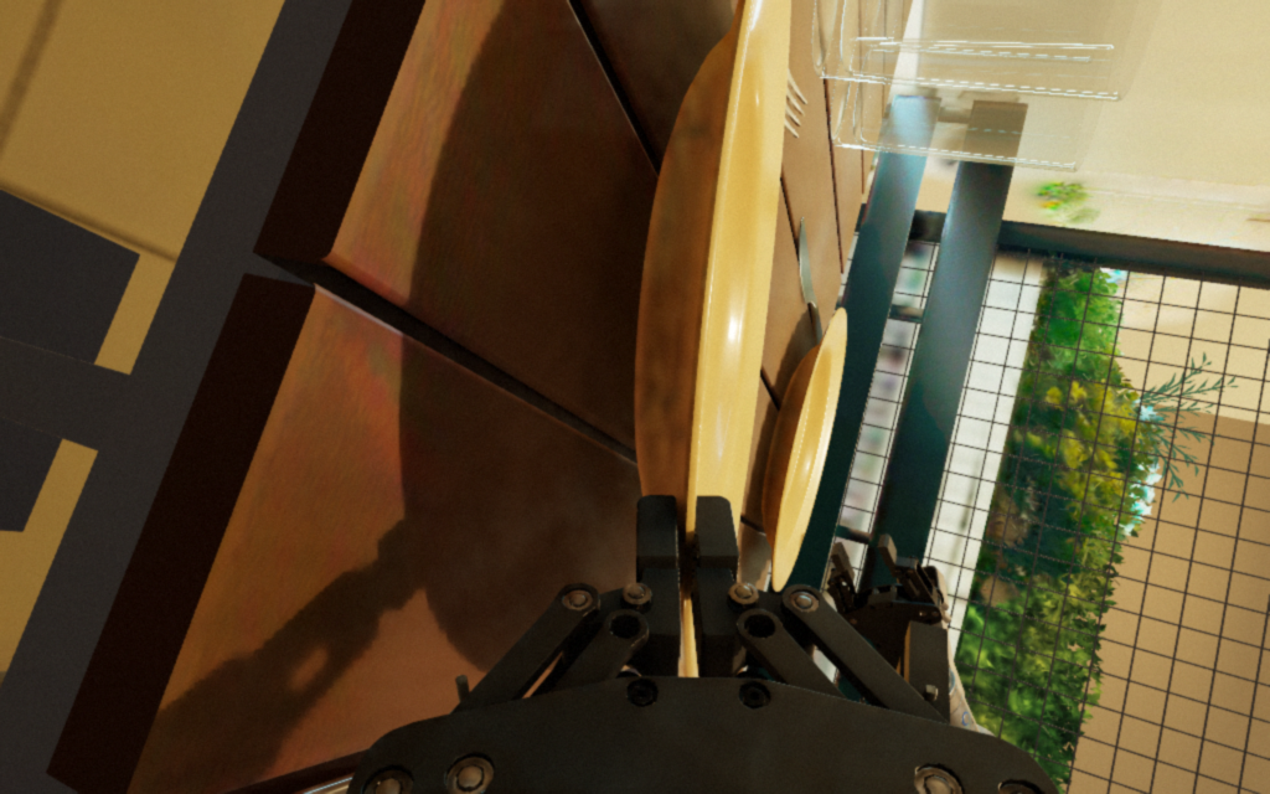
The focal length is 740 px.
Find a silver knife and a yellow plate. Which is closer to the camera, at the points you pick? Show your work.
Silver knife: pixel (810, 295), depth ≈ 54.4 cm
Yellow plate: pixel (800, 436), depth ≈ 64.4 cm
Compare the depths: 54.4 < 64.4
Answer: silver knife
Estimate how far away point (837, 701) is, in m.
0.10
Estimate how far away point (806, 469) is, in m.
0.66
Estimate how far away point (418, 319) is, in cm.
14.2
